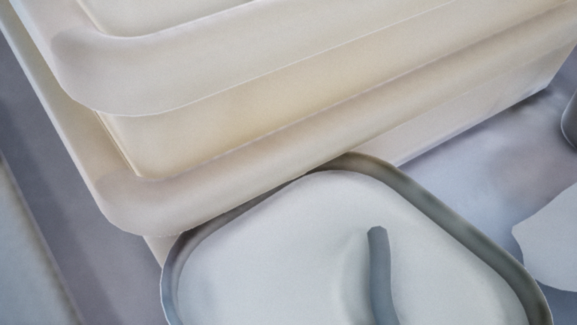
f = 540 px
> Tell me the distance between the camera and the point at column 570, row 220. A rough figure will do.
Approximately 23 cm.
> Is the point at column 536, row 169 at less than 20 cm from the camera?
Nope.
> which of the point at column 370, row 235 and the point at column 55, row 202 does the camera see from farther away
The point at column 55, row 202.
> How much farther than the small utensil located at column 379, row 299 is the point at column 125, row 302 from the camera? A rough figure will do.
Approximately 5 cm.
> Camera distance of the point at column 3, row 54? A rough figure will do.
Approximately 35 cm.
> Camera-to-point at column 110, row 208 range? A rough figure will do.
Approximately 18 cm.
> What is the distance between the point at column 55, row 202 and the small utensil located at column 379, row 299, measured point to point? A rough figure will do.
Approximately 17 cm.
